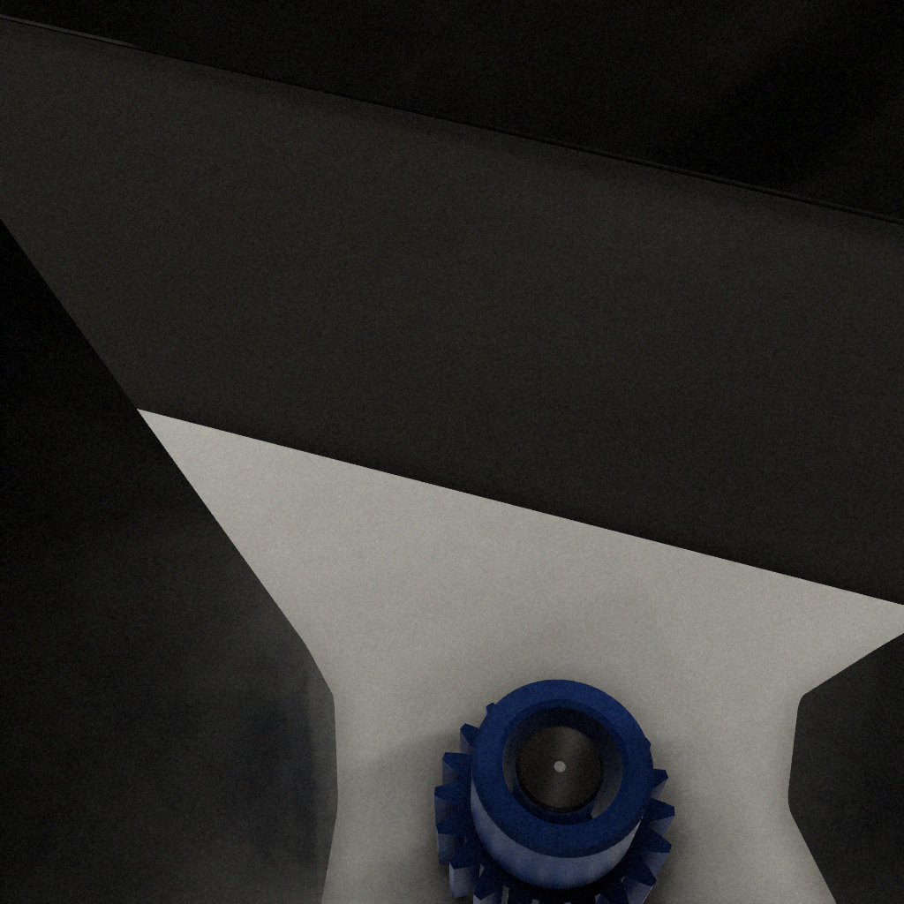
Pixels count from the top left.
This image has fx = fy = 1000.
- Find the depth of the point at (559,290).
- 15.9 cm
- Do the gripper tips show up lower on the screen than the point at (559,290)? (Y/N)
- Y
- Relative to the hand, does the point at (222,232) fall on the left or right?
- Left
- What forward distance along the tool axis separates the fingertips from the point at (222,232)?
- 9.2 cm
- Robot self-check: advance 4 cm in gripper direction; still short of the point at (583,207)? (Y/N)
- Y
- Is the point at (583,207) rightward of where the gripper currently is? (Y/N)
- Y
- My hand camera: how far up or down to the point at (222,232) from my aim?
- Up: 3.8 cm
